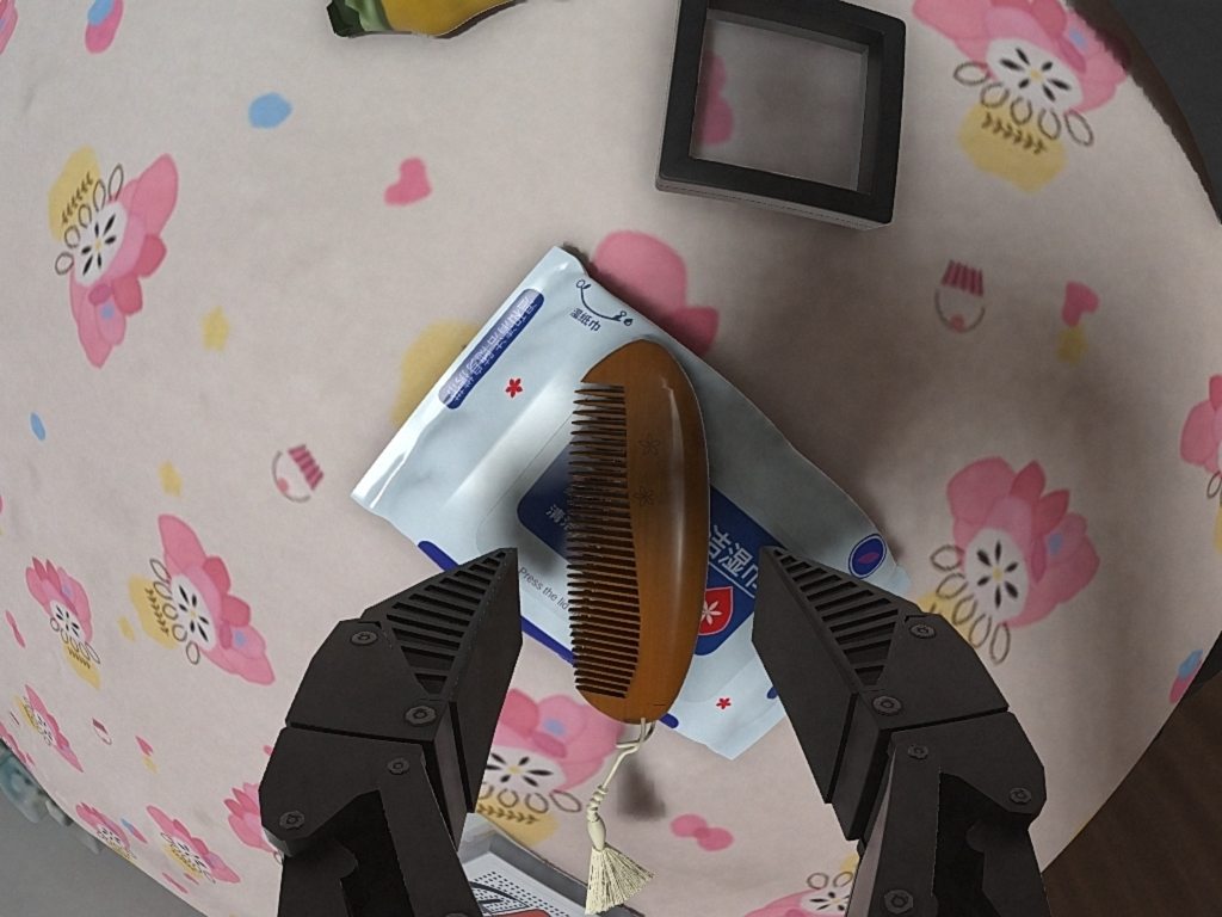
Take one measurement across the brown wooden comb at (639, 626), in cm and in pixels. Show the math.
Actual size ≈ 4.0 cm
Endpoints: (569, 626), (700, 626)
Size in the image = 700 - 569 = 131 px
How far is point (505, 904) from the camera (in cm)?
25.1
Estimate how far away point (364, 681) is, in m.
0.087
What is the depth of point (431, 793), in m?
0.063
